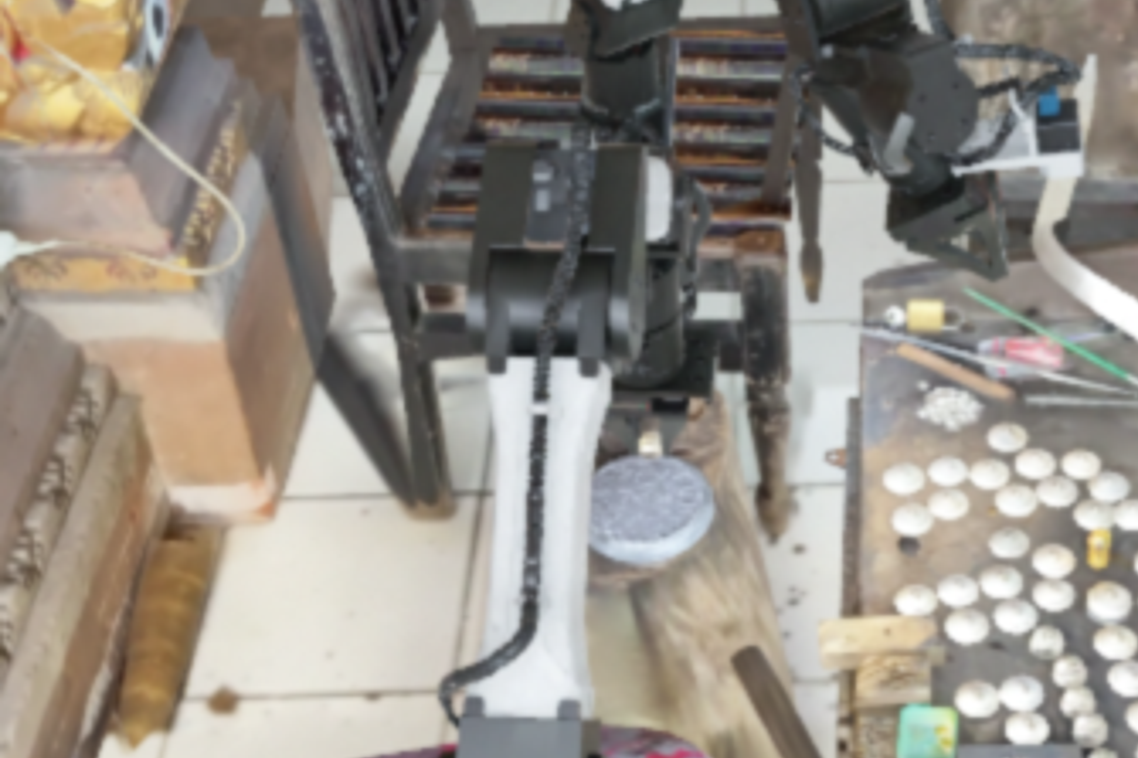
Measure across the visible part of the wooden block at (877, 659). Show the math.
Real size ~ 7.9 cm
Endpoints: (822, 663), (944, 656)
Apparent size = sqrt((944 - 822)**2 + (663 - 656)**2) = 122 px
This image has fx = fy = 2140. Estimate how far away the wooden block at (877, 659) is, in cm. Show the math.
Depth = focal length * real size / apparent size = 2140 * 7.9 / 122 = 138.6 cm
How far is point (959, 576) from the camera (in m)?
1.435
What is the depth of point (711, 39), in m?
2.576
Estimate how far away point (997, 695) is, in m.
1.358
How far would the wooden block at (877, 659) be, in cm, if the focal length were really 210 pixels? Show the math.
Depth = focal length * real size / apparent size = 210 * 7.9 / 122 = 13.6 cm
